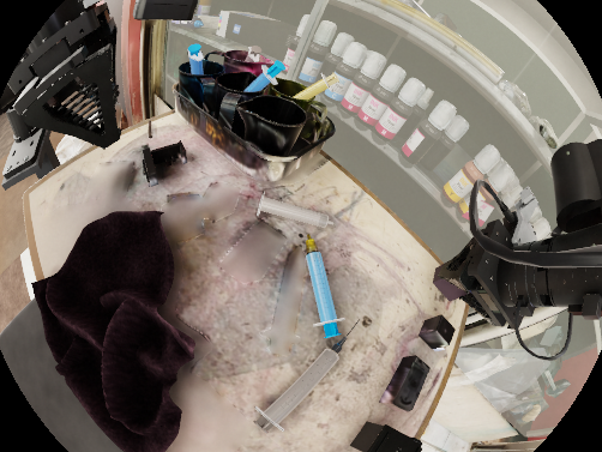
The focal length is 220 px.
Tell me if the black cartridge at (408, 381) is nearer to the camera than 300 millimeters.
A) No B) Yes
B)
Measure how far the black cup at (270, 127) and the black cartridge at (408, 381) are from each other.
A) 681 millimeters B) 278 millimeters C) 435 millimeters
B)
Which is closer: the spot at (356, 294), the dark purple cloth at (134, 410)?
A) the spot at (356, 294) B) the dark purple cloth at (134, 410)
B)
Check which of the black tray at (250, 163) and the spot at (356, 421) is farther from the camera.
A) the spot at (356, 421) B) the black tray at (250, 163)
B)
Let me check the distance from the clear syringe at (288, 396) to the black tray at (250, 163).
A) 223 millimeters B) 816 millimeters C) 116 millimeters D) 426 millimeters
A)
Depth of the clear syringe at (288, 396) from the viewer?
A) 37 millimeters B) 57 millimeters C) 88 millimeters D) 136 millimeters
D)
how far away is the spot at (351, 409) from the dark purple cloth at (134, 410)
A) 353 millimeters B) 178 millimeters C) 90 millimeters D) 45 millimeters
B)
